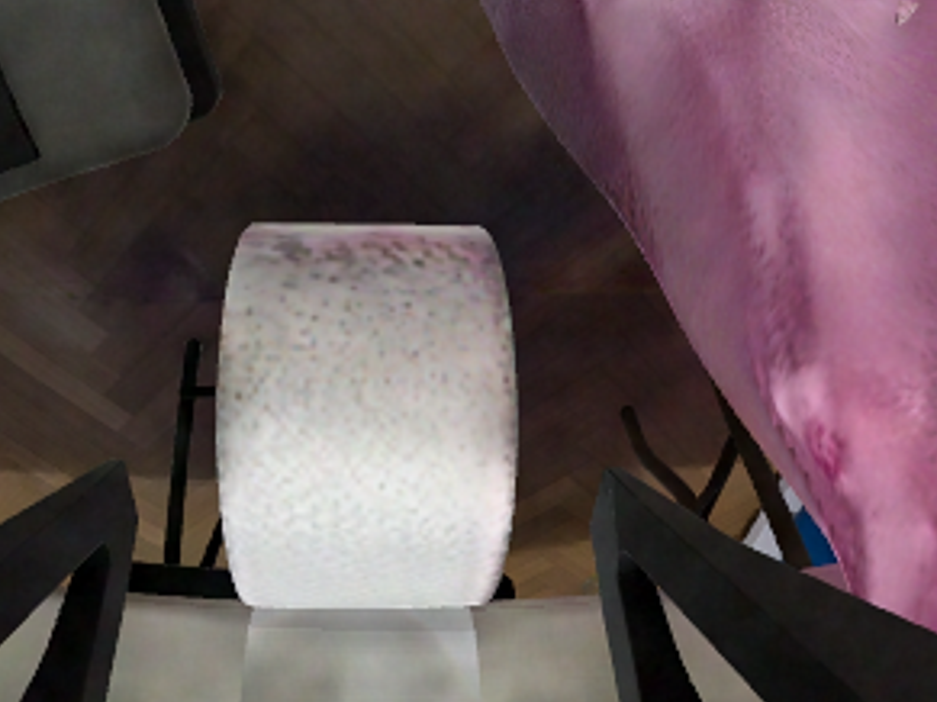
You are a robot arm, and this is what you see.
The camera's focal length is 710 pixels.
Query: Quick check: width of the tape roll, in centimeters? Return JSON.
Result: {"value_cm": 4.9}
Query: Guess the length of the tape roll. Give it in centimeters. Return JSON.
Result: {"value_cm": 7.2}
